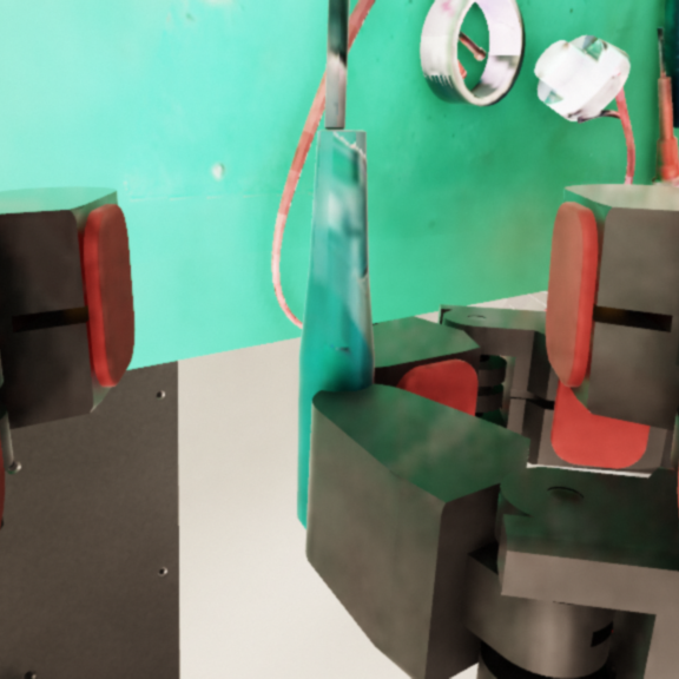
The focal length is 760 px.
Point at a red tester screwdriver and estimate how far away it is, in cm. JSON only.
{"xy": [670, 155], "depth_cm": 47.8}
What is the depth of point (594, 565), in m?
0.110
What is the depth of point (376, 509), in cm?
14.2
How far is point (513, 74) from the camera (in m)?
0.352
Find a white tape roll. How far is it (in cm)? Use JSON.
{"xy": [512, 44], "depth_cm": 35.3}
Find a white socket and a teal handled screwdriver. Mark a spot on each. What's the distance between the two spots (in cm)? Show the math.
White socket: at (565, 68), depth ≈ 36.6 cm
Teal handled screwdriver: at (336, 321), depth ≈ 17.0 cm
Gap across the image ≈ 17.0 cm
Depth gap = 36.6 − 17.0 = 19.6 cm
Total distance = √(gap across the image² + depth gap²) = √(17.0² + 19.6²) = 25.9 cm
